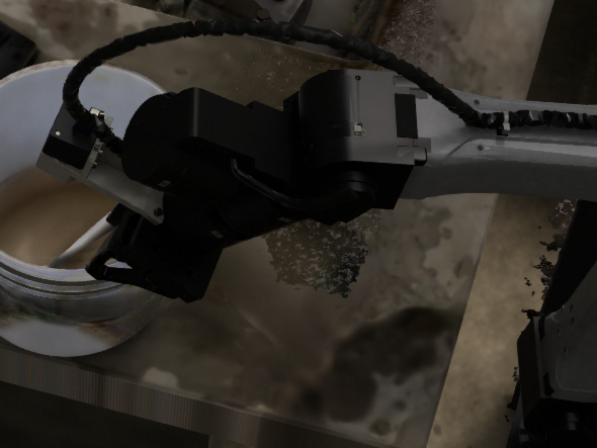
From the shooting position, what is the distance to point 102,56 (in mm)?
1592

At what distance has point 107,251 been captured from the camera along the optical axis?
69.97 inches

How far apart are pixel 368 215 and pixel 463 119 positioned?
0.552m

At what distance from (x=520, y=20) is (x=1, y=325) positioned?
0.532m

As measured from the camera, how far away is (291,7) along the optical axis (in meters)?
2.370

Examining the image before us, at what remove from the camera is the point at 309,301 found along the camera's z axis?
83.68 inches

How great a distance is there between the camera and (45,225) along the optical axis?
2099 millimetres

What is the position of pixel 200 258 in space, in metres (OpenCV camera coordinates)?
(-0.065, 0.023, 1.754)

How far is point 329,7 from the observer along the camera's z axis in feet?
8.039

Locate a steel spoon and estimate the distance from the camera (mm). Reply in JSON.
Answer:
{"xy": [85, 239], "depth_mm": 2063}

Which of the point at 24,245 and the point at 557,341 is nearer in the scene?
the point at 557,341

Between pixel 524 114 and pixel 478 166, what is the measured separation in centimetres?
4.3

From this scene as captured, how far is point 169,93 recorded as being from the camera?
1.664m

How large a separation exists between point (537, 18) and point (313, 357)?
382 mm

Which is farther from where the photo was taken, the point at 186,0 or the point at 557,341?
the point at 186,0

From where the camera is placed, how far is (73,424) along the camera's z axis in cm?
271.2

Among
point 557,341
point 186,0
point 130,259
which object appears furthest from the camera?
point 186,0

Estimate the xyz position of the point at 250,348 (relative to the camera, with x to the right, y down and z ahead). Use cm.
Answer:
(-3.8, 9.8, 210.2)
